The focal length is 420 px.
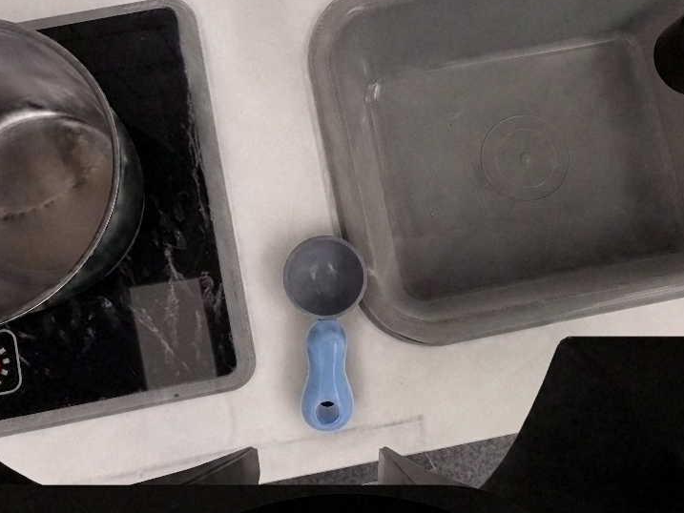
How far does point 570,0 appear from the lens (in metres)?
0.235

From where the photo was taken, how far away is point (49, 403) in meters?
0.192

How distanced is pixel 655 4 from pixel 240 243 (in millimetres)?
280

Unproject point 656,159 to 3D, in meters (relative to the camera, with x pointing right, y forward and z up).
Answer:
(0.204, 0.271, 0.063)

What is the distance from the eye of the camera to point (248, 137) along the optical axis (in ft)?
0.682

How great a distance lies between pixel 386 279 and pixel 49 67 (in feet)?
0.586

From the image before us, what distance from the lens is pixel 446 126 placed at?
0.274 meters

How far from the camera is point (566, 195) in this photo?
26.9 centimetres

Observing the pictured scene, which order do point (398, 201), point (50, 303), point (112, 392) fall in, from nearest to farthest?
point (50, 303) < point (112, 392) < point (398, 201)

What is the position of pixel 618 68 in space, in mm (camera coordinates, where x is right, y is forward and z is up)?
(183, 277, 125)

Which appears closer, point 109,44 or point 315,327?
point 315,327

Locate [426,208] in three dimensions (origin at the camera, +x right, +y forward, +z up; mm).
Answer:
(54, 269, 31)

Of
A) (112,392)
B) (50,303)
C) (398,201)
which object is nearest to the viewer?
(50,303)

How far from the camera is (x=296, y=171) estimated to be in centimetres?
20.6

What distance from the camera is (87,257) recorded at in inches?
5.90

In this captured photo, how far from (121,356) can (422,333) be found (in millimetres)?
139

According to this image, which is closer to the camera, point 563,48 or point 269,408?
point 269,408

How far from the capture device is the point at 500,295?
0.228 meters

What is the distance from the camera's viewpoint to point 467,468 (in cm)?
80.4

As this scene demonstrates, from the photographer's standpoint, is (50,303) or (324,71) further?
(324,71)

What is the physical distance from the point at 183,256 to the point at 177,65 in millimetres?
94

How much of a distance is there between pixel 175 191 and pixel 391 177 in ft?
0.435

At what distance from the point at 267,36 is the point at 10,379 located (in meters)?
0.203
